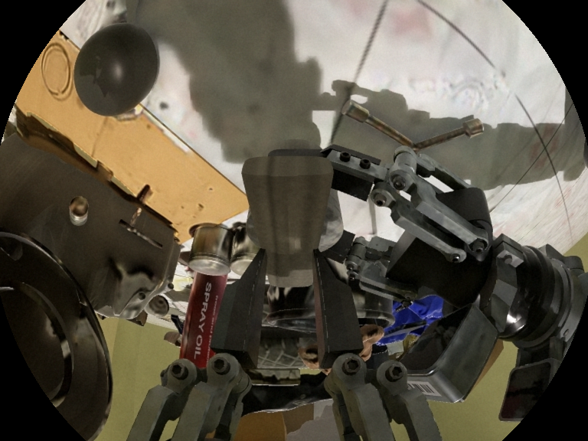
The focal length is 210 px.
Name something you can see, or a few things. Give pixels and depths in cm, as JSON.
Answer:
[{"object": "dark grey block", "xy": [283, 184], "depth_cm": 6.7}, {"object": "small piston", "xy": [213, 262], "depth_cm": 24.0}, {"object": "dark grey dome", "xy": [122, 66], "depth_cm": 7.5}]

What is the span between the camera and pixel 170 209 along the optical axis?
0.23m

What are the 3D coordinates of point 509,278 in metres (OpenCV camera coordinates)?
(0.111, 0.030, 0.063)

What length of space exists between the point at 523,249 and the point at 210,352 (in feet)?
1.15

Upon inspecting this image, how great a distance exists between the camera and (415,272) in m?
0.11

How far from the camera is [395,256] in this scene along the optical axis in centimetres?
11.8

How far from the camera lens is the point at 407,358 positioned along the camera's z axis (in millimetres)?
78

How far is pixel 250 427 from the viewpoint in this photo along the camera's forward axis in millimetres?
290

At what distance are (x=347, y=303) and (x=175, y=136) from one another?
0.18 metres

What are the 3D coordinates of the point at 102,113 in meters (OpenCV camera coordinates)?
(-0.146, -0.082, 0.097)

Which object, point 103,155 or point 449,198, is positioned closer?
point 449,198

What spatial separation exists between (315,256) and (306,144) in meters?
0.07

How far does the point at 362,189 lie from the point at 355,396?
0.258 feet

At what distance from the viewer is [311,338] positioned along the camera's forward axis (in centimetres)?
37.1

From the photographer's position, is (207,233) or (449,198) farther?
(207,233)

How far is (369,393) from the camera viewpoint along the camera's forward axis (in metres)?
0.04

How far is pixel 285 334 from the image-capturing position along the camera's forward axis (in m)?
0.38

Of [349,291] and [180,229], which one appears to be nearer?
[349,291]
